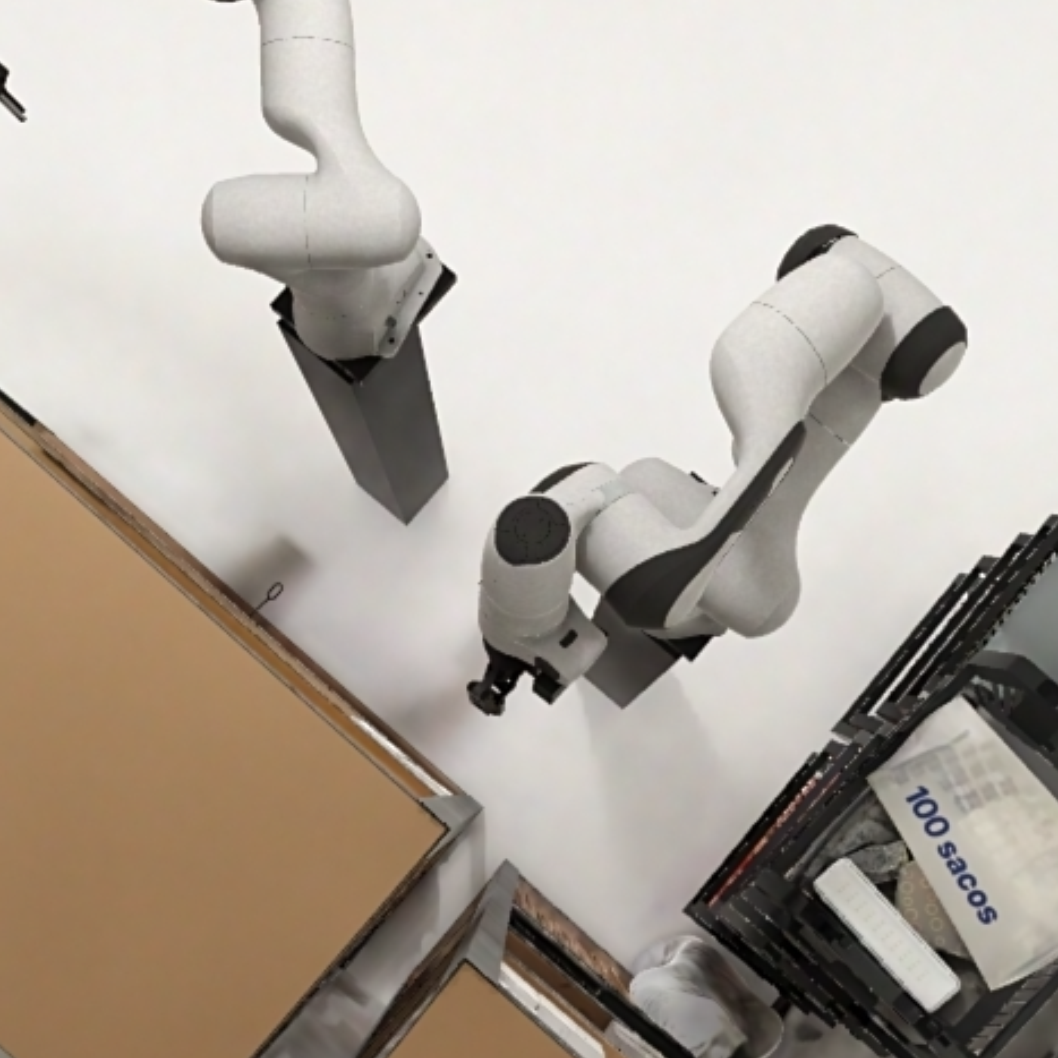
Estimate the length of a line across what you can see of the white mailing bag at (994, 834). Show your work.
Real span: about 17.6 cm
Endpoints: (926, 878), (1055, 797)
Span in pixels = sqrt((1055 - 926)^2 + (878 - 797)^2) = 152 px
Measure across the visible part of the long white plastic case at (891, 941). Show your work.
Real span: about 19.9 cm
Endpoints: (826, 870), (946, 1000)
Span in pixels = sqrt((946 - 826)^2 + (1000 - 870)^2) = 177 px
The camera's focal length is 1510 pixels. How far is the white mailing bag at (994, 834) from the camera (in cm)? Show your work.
Depth = focal length * real span / span in pixels = 1510 * 17.6 / 152 = 174.8 cm
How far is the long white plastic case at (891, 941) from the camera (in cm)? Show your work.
Depth = focal length * real span / span in pixels = 1510 * 19.9 / 177 = 169.8 cm
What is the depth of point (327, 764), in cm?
129.7
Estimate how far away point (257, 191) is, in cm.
173.2
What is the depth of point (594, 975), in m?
2.40
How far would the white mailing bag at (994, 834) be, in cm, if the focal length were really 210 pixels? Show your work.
Depth = focal length * real span / span in pixels = 210 * 17.6 / 152 = 24.3 cm
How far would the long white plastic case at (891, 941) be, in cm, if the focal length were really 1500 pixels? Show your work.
Depth = focal length * real span / span in pixels = 1500 * 19.9 / 177 = 168.6 cm
